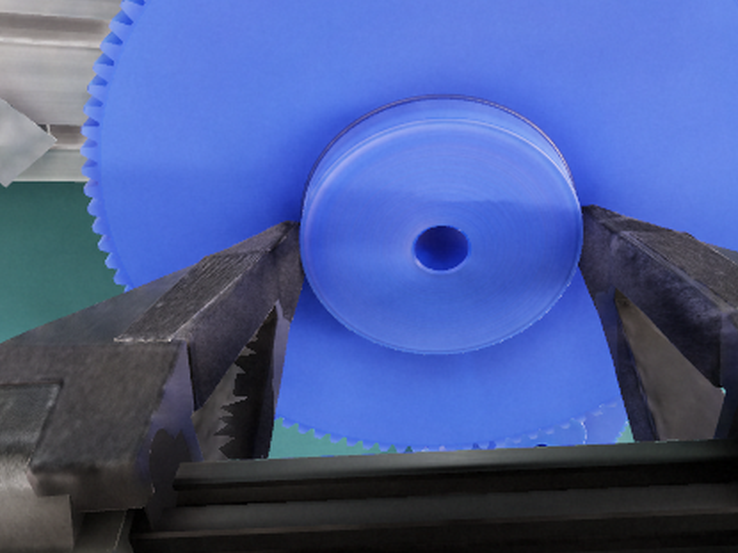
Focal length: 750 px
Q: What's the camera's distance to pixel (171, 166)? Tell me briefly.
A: About 6.3 in from the camera.
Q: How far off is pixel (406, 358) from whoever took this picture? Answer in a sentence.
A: Its depth is about 7.5 in.
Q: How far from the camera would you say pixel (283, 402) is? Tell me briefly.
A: 7.9 in, roughly.
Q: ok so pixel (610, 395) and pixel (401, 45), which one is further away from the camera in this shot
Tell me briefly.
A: Farther: pixel (610, 395)
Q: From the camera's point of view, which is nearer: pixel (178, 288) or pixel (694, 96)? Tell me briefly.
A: Closer: pixel (178, 288)
